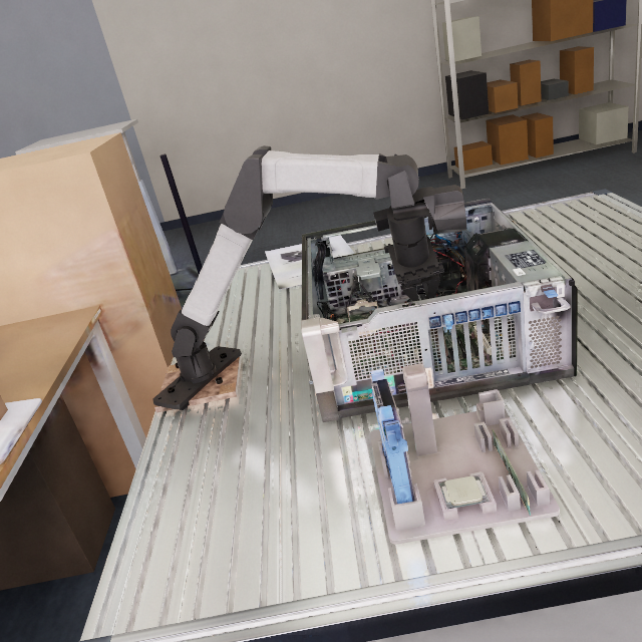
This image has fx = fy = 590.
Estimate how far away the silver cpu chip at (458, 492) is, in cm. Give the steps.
Actual size ≈ 5.2 cm
Edge pixels: (443, 495), (483, 488)
Size in pixels = √((483 - 443)² + (495 - 488)²) = 41 px
Depth = focal length × actual size / size in pixels = 590 × 5.2 / 41 = 74.8 cm
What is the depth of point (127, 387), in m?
2.011
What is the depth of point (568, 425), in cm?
84.8
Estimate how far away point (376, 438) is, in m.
0.893
